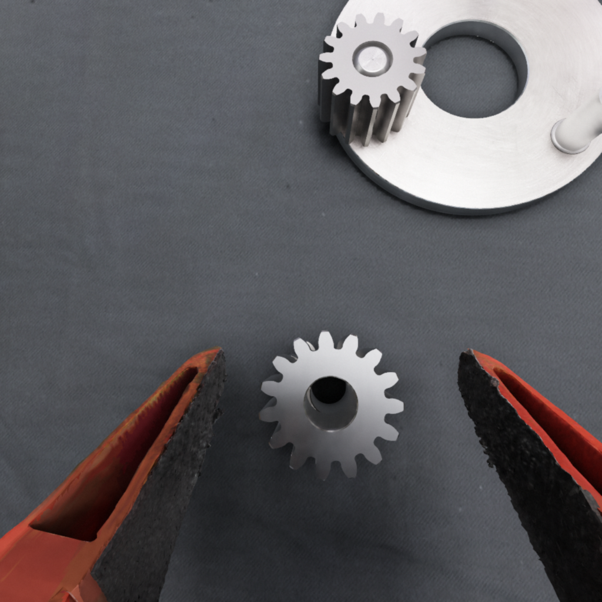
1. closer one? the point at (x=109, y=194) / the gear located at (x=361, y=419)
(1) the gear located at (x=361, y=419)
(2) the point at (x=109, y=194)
(1)
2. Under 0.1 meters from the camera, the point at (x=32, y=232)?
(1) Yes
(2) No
(2)
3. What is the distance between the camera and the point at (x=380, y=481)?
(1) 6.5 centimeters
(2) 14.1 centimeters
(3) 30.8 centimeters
(2)
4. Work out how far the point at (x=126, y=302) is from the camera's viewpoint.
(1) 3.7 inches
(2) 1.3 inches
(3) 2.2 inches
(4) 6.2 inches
(4)
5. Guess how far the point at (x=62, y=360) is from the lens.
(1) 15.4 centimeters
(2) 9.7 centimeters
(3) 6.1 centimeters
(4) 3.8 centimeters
(1)
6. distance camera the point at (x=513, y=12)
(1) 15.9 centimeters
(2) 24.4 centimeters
(1)
